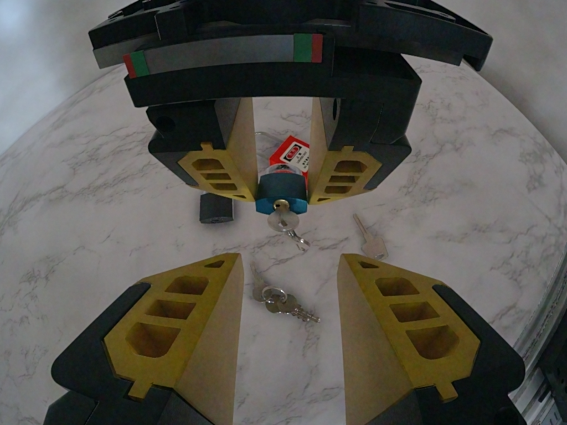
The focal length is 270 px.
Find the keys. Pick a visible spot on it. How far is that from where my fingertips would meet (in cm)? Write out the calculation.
Where the fingertips would meet: at (291, 258), depth ≈ 9.9 cm
Keys: at (290, 223), depth ≈ 11.5 cm
Ahead = object depth − fingertip depth = 11.5 − 9.9 = 1.6 cm
Right of the fingertips ≈ 0.0 cm
Down from the fingertips ≈ -1.2 cm
Total distance = √(ahead² + right² + down²) = √(1.6² + 0.0² + (-1.2)²) = 2.0 cm
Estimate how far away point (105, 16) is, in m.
0.30
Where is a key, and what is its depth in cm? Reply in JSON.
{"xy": [370, 249], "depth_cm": 23.4}
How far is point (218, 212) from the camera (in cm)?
24.0
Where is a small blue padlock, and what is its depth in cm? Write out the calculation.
Location: (274, 184)
Edge pixels: (257, 189), (306, 188)
Apparent size = √((306 − 257)² + (189 − 188)²) = 49 px
Physical size ≈ 2.4 cm
Depth = focal length × physical size ÷ apparent size = 270 × 2.4 ÷ 49 = 13.2 cm
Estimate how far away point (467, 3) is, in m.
0.33
